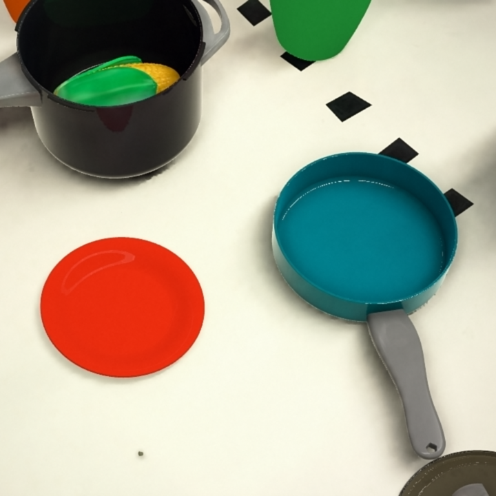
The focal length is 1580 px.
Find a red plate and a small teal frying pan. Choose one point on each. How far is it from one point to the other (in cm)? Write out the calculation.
Red plate: pixel (129, 321), depth ≈ 95.0 cm
Small teal frying pan: pixel (340, 220), depth ≈ 100.0 cm
Gap in the image plane ≈ 14.5 cm
Depth gap = 100.0 − 95.0 = 5.0 cm
Straight-line distance = √(gap in the image plane² + depth gap²) = √(14.5² + 5.0²) = 15.3 cm
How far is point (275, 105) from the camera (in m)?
1.052
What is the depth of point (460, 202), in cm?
101.7
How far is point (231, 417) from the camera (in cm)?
92.0
